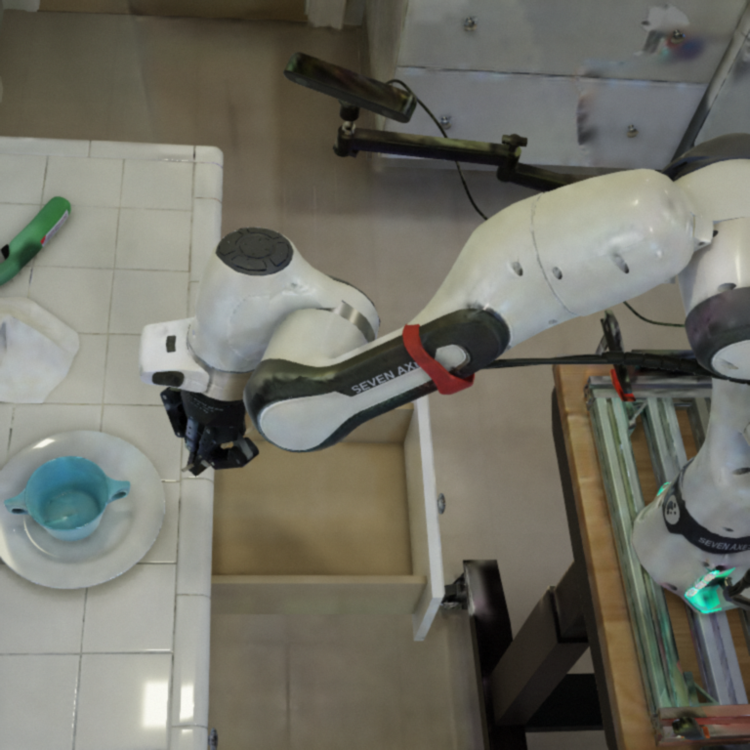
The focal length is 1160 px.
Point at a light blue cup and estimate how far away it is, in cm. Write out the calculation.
Position in the image: (82, 484)
Edges: (47, 531), (87, 459)
Size in the image = sqrt((87 - 47)^2 + (531 - 459)^2) = 82 px
Actual size: about 9.9 cm
Distance from the camera = focal length * actual size / size in the image = 1160 * 9.9 / 82 = 140.0 cm
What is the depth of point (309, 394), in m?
1.010
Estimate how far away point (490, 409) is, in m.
2.693
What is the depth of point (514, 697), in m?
1.960
